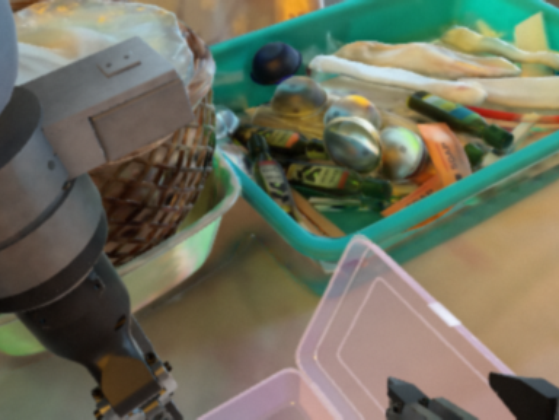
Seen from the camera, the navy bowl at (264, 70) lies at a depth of 0.703 meters.
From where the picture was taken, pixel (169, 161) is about 0.470 meters away.
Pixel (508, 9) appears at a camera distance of 0.785 meters.
